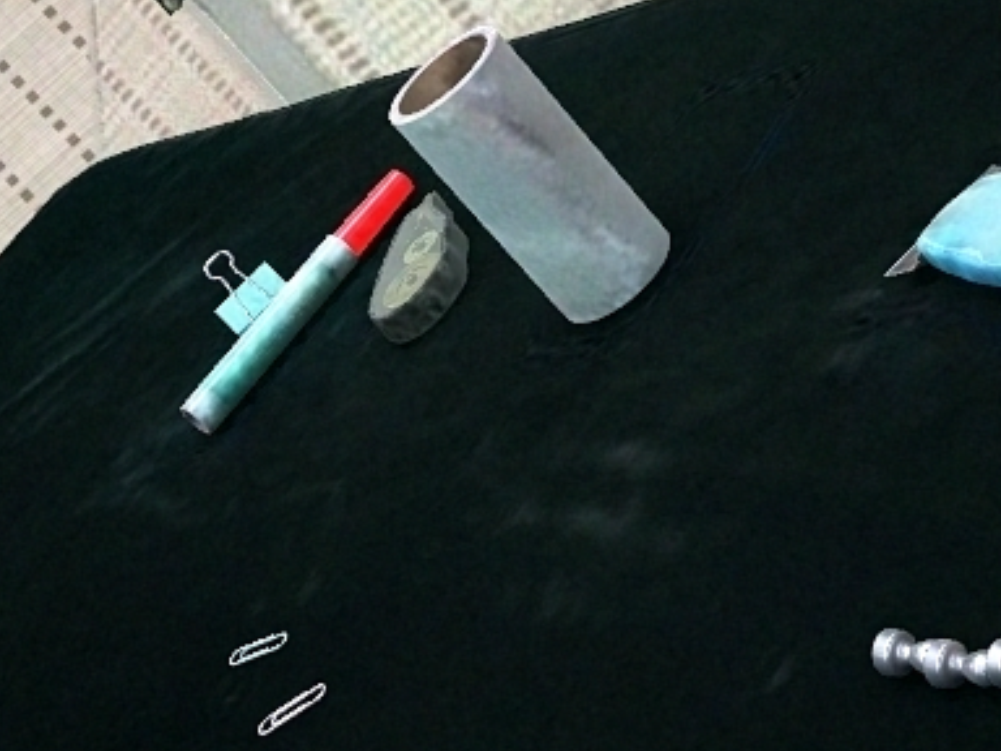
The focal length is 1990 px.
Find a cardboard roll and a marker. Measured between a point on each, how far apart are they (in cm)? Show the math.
Cardboard roll: pixel (525, 207), depth ~ 65.6 cm
Marker: pixel (298, 306), depth ~ 85.5 cm
Offset across the image ~ 9.2 cm
Depth offset = 85.5 - 65.6 = 19.9 cm
Distance = sqrt(offset across the image**2 + depth offset**2) = sqrt(9.2**2 + 19.9**2) = 21.9 cm
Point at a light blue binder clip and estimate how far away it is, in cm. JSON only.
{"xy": [248, 309], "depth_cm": 90.6}
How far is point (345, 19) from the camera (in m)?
1.18
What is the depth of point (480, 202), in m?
0.66
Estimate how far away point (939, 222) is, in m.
0.55
